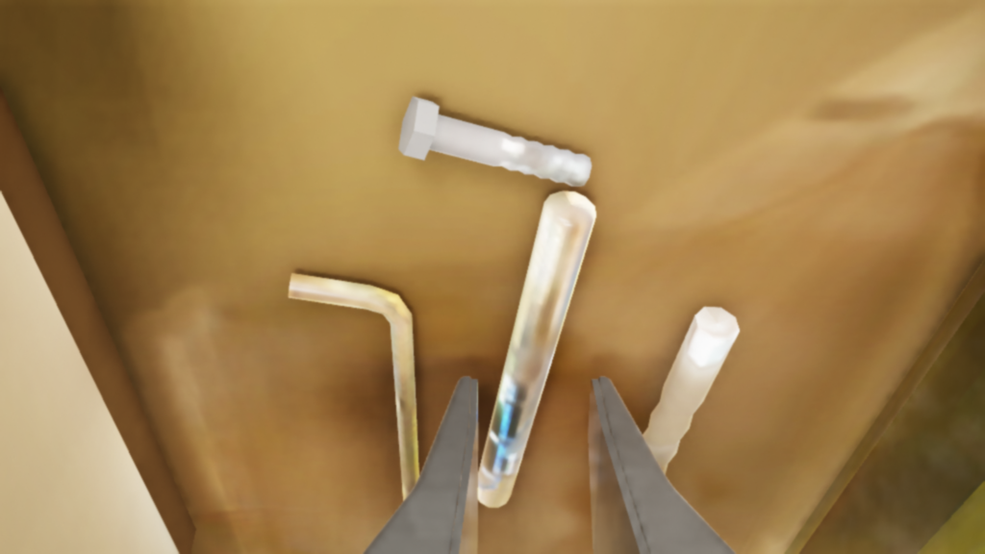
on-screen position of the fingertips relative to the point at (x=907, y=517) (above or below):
above
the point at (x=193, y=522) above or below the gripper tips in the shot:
below
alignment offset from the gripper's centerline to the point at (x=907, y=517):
right 8.0cm / down 4.4cm
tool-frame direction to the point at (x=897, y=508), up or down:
down
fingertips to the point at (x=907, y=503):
9.0cm
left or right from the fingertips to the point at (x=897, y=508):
right
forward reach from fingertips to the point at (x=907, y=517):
2.6cm
